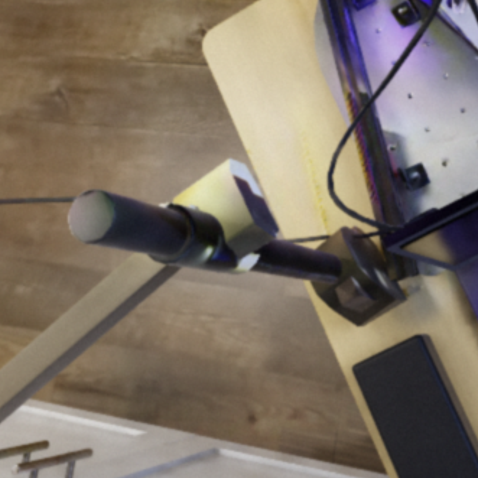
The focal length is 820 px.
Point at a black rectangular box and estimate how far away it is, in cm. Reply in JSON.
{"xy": [454, 461], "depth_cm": 72.7}
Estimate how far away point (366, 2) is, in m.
0.86
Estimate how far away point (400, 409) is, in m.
0.75
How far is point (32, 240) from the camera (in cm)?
180.9
